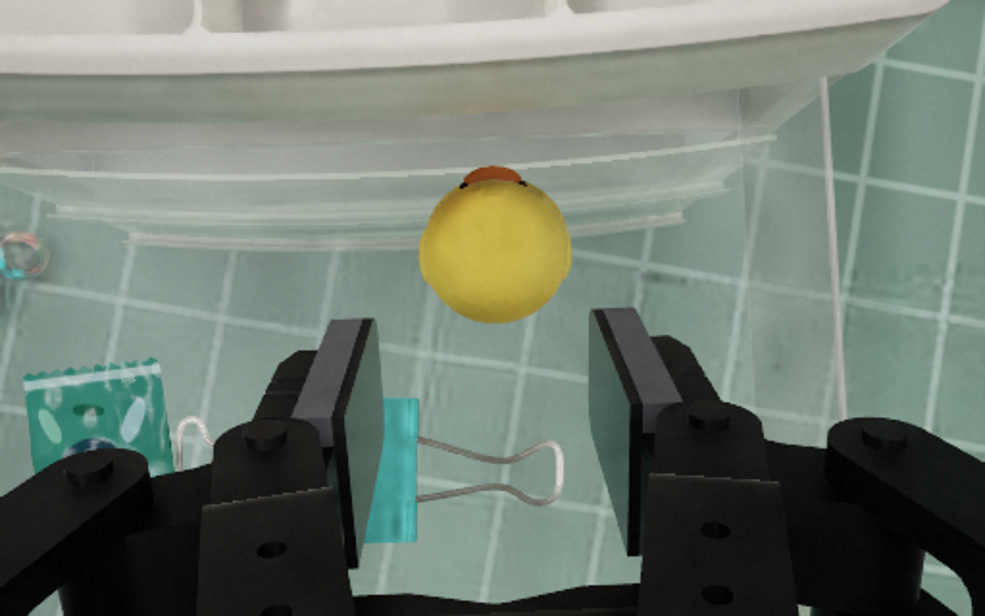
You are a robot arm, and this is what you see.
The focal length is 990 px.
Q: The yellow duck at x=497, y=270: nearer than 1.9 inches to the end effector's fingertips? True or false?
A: false
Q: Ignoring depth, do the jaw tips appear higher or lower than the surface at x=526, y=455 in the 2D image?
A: higher
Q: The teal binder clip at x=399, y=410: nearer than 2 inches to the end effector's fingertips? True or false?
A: false
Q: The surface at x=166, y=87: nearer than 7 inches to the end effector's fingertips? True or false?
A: true
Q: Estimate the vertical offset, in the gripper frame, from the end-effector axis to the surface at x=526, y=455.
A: down: 2.0 inches
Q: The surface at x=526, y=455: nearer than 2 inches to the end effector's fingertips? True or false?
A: false
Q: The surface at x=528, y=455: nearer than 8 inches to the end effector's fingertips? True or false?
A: true
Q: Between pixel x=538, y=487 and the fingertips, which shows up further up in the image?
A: the fingertips
